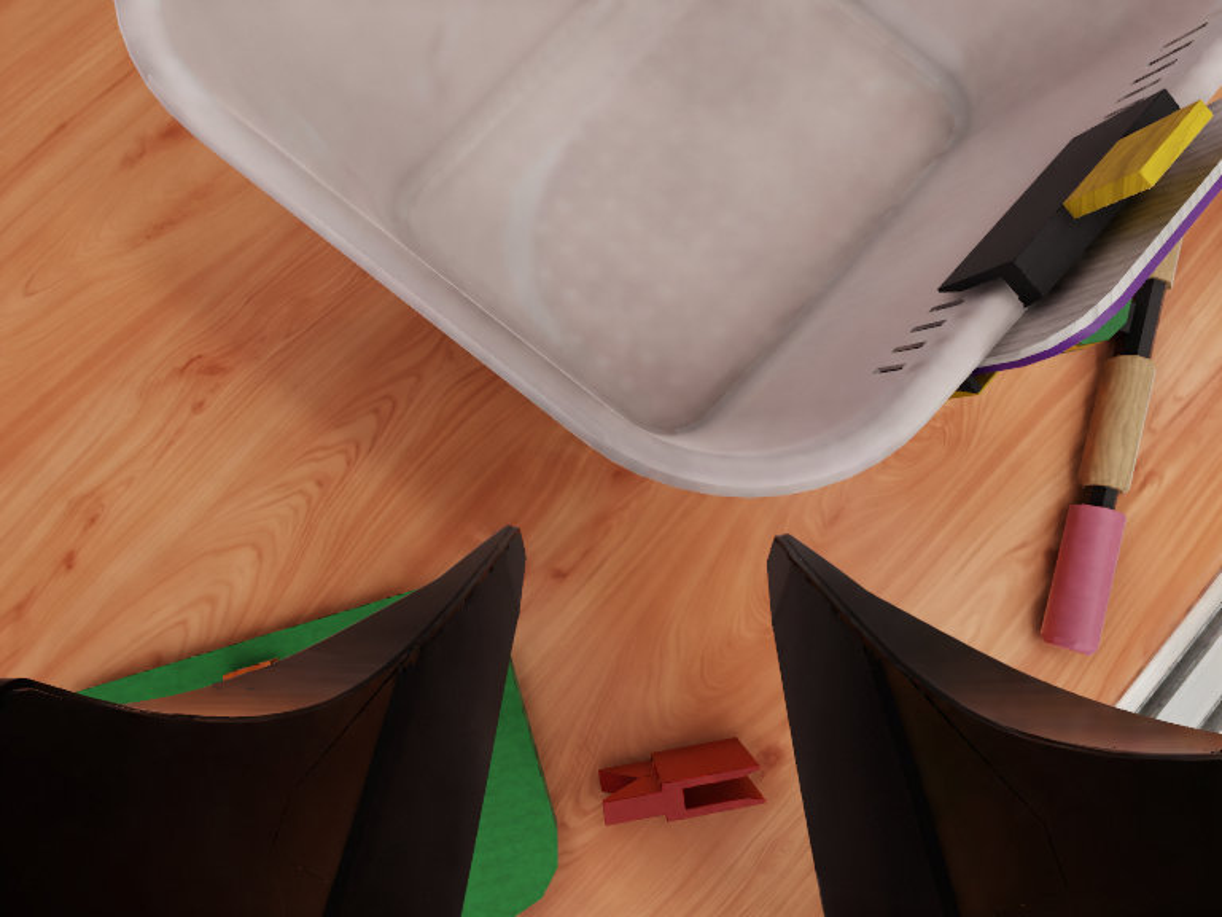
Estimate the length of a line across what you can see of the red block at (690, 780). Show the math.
Physical span ≈ 6.9 cm
Endpoints: (608, 796), (760, 768)
Span in the image = √((760 − 608)² + (796 − 768)²) = 155 px
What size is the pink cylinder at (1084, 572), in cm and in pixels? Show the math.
Physical span ≈ 7.5 cm
Endpoints: (1067, 649), (1099, 506)
Span in the image = √((1099 − 1067)² + (649 − 506)²) = 147 px
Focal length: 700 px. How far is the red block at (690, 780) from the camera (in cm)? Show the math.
Distance = focal length × physical span ÷ span in the image = 700 × 6.9 ÷ 155 = 31.2 cm
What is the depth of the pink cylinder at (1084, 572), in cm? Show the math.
Distance = focal length × physical span ÷ span in the image = 700 × 7.5 ÷ 147 = 35.7 cm
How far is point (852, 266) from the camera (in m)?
0.38
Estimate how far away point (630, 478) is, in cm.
36.6
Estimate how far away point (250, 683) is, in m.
0.07
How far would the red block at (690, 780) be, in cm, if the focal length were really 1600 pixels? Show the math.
Distance = focal length × physical span ÷ span in the image = 1600 × 6.9 ÷ 155 = 71.2 cm
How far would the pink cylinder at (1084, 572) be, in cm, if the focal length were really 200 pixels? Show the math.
Distance = focal length × physical span ÷ span in the image = 200 × 7.5 ÷ 147 = 10.2 cm
